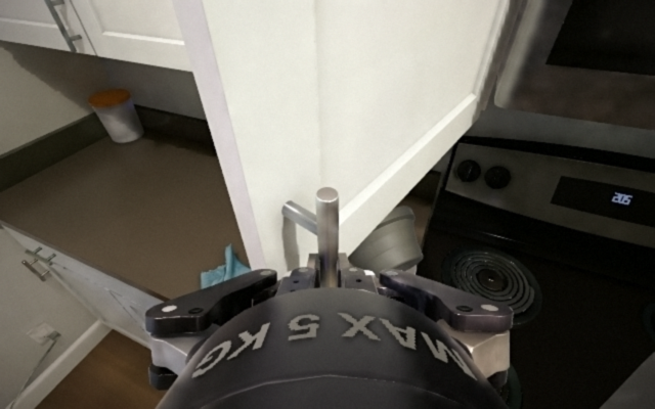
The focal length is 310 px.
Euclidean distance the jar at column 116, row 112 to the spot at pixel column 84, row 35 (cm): 55.2
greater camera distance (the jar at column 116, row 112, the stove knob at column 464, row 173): jar
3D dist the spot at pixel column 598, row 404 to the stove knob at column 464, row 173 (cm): 53.8
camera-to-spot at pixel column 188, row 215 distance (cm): 99.4
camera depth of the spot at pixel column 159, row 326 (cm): 10.4
